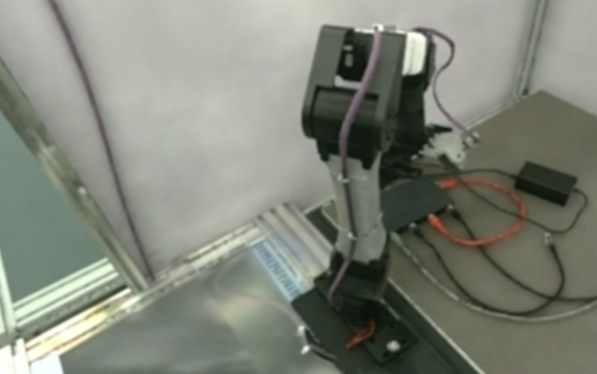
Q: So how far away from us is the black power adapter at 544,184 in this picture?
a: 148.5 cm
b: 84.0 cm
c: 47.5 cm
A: b
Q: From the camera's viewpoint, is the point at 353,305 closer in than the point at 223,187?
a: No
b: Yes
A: b
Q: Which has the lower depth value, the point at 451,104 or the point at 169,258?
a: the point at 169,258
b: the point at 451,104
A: a
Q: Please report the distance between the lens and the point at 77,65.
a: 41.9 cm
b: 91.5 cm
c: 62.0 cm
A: c
